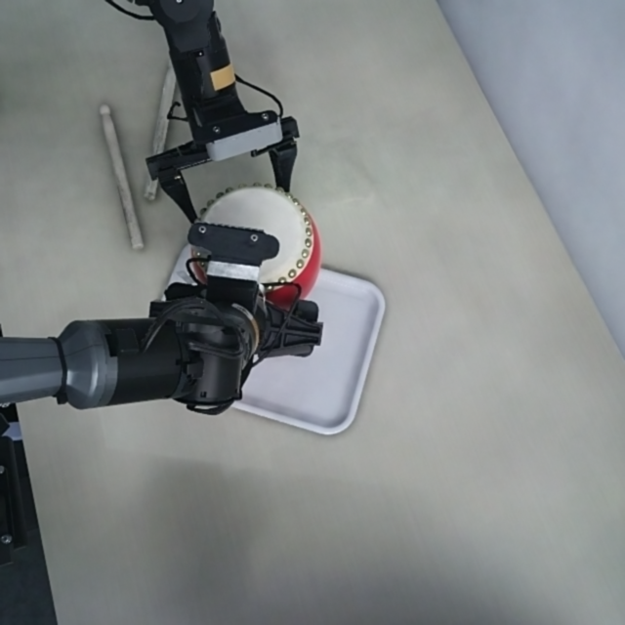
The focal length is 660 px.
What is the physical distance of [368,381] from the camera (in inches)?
30.56

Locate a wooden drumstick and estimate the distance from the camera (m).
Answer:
(109, 142), 0.876 m

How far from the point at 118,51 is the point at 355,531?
73.4 centimetres

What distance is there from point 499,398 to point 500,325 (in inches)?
3.61

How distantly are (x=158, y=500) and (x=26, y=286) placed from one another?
1.031 feet

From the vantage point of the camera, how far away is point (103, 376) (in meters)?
0.402

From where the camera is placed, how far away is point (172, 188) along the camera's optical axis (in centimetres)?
68.4

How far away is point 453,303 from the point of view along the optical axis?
0.814 m

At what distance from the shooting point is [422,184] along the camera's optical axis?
2.874ft

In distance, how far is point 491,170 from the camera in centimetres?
88.5

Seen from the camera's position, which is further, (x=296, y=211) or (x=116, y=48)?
(x=116, y=48)

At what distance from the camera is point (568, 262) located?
837 mm

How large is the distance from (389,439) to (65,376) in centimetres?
43.8

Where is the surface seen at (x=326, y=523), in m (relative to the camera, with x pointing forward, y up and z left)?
(0.717, -0.230, -0.015)

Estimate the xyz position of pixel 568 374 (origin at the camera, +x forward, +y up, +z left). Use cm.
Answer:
(78.2, -7.3, -30.4)

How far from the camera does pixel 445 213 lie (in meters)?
0.860

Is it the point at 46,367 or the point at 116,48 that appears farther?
the point at 116,48

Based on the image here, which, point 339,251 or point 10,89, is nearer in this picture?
point 339,251
